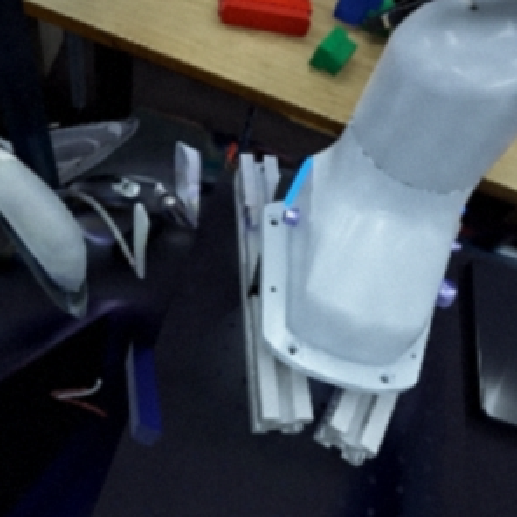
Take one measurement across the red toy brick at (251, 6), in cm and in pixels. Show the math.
Physical size ≈ 12.7 cm
Edge pixels: (218, 1), (310, 17)
Apparent size = √((310 - 218)² + (17 - 1)²) = 93 px
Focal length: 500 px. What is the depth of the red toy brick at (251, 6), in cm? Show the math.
Distance = focal length × physical size / apparent size = 500 × 12.7 / 93 = 68.3 cm
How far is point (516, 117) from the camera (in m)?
0.302
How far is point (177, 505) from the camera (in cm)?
39.1
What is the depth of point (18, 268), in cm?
50.1
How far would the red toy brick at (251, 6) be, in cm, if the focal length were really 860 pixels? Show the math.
Distance = focal length × physical size / apparent size = 860 × 12.7 / 93 = 117.4 cm
